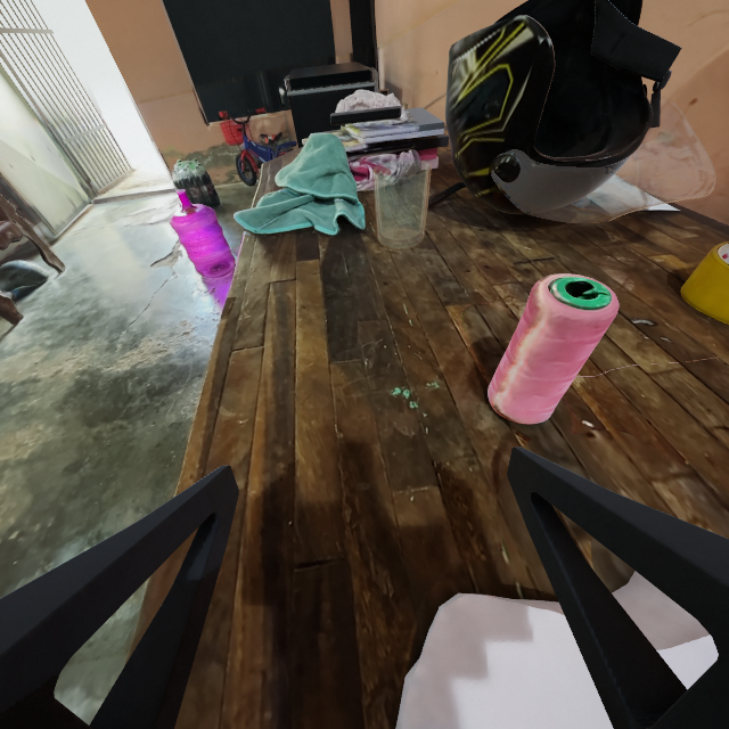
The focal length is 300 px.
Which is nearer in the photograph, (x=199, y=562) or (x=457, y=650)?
(x=199, y=562)

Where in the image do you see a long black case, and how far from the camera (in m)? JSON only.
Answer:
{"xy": [362, 114], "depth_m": 0.638}

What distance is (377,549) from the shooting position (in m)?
0.192

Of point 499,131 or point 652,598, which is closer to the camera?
point 652,598

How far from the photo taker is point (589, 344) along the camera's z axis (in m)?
0.175

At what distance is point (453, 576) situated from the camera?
0.589ft

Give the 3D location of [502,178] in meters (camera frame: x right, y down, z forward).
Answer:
(0.176, -0.237, 0.376)

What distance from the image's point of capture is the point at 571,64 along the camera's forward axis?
42.9 cm

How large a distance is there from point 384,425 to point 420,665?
145 mm

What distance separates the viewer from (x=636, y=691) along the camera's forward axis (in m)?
0.066

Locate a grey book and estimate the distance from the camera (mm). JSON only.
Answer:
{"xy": [417, 120], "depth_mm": 634}

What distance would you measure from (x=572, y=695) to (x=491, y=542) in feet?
0.230

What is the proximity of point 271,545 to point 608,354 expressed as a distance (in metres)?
0.337

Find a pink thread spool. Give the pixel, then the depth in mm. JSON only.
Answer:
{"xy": [545, 374], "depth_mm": 195}

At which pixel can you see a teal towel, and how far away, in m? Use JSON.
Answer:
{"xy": [320, 165], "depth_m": 0.541}

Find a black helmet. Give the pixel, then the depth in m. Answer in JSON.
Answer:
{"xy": [531, 122], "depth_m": 0.328}

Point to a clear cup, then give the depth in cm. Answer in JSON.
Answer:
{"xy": [399, 224], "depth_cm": 42.4}

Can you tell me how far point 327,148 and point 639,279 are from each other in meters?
0.536

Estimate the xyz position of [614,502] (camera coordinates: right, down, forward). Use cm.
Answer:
(5.6, 3.1, 6.6)

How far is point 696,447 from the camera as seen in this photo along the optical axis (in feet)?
0.722

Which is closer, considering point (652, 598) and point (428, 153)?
point (652, 598)

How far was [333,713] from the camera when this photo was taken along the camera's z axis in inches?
5.79

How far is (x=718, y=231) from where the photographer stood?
417mm
